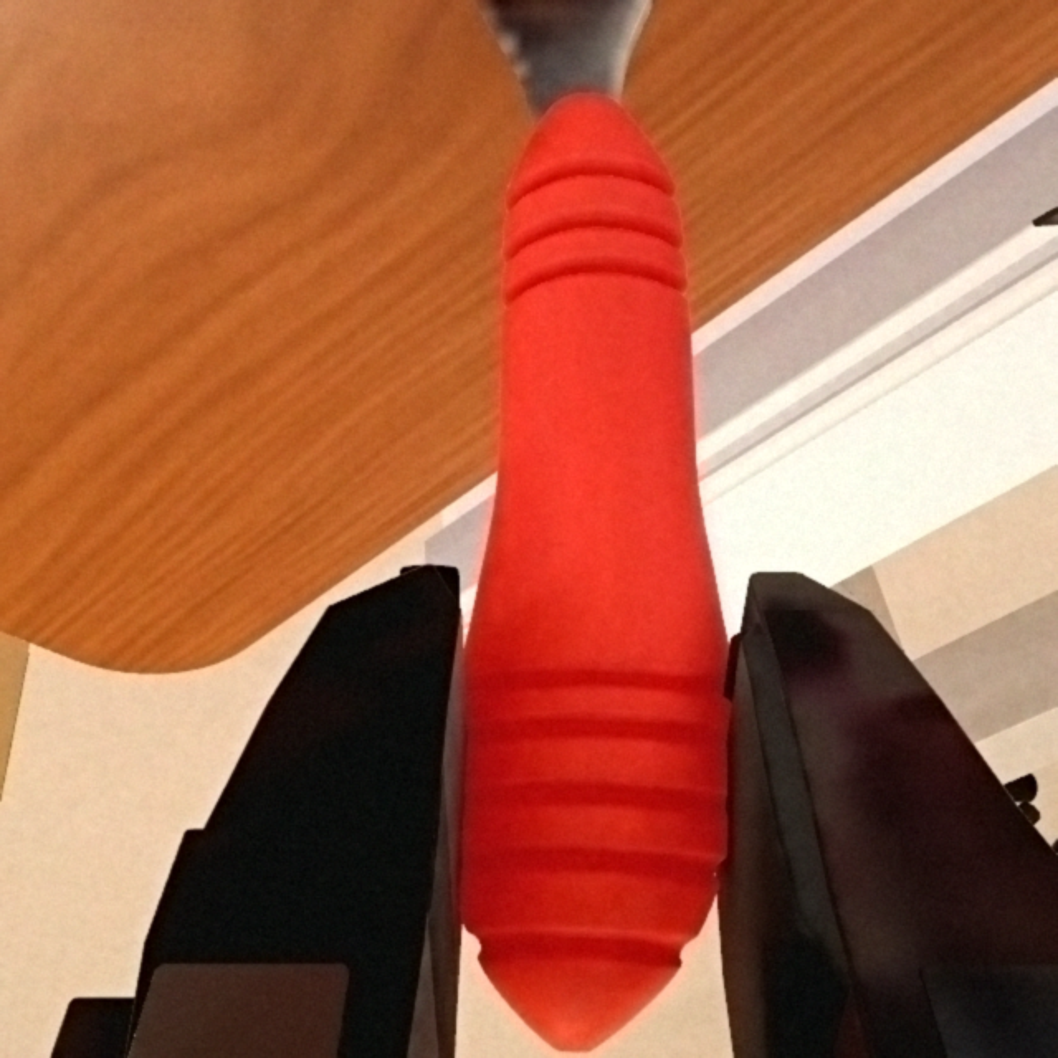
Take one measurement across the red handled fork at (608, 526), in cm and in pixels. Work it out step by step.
True size ≈ 1.9 cm
Edge pixels: (491, 524), (705, 528)
Apparent size = √((705 − 491)² + (528 − 524)²) = 214 px
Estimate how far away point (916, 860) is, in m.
0.07
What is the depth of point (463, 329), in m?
0.23
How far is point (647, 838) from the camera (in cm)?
8.7
